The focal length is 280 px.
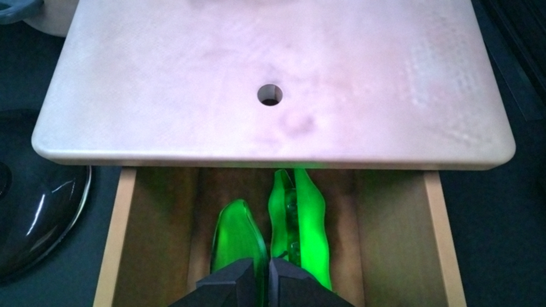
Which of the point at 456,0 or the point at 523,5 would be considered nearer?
the point at 456,0

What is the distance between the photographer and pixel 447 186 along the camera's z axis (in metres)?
0.19

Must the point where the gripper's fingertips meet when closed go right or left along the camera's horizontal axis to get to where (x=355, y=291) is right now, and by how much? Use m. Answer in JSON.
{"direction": "right", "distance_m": 0.050}

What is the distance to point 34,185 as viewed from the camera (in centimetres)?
17.6

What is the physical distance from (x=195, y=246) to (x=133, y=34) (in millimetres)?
116

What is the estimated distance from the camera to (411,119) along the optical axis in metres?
0.09

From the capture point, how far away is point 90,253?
0.17m

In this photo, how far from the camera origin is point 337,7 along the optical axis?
0.10 metres

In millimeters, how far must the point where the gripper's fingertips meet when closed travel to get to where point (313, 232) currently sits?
42

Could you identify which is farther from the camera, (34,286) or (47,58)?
(47,58)

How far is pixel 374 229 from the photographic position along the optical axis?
140 millimetres

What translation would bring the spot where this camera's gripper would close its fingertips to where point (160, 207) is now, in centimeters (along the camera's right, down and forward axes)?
(-4.3, -2.3, 0.7)

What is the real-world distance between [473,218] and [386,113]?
0.491ft

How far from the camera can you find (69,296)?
0.17 metres

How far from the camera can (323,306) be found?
60mm

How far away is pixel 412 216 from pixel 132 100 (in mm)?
106

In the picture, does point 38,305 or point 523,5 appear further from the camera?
point 523,5

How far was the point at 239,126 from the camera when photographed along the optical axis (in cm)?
8.7

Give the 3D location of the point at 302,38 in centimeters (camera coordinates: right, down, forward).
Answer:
(1.0, -4.1, 9.9)

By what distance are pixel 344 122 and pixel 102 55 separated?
0.09 m

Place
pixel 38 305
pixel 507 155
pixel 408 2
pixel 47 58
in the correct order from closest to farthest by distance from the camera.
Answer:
pixel 507 155, pixel 408 2, pixel 38 305, pixel 47 58

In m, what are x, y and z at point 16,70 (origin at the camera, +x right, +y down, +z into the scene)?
(-0.206, -0.067, 0.223)

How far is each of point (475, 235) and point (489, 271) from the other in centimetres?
2.2

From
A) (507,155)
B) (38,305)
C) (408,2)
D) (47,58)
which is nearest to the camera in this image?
(507,155)

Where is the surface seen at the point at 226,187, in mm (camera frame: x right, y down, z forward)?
(-29, 21, 175)

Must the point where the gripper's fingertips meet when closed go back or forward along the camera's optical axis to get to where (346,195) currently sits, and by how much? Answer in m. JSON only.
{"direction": "forward", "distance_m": 0.065}

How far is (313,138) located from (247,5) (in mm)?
59
